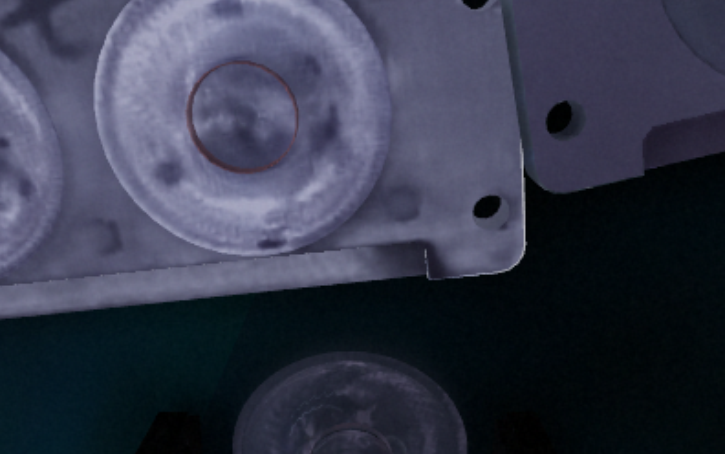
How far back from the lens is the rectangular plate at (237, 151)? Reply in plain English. It's roughly 117mm from the lens.
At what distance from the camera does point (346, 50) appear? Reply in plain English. 111mm or so.
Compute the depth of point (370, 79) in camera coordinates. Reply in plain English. Estimated at 112mm.
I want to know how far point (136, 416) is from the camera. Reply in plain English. Maybe 143mm.
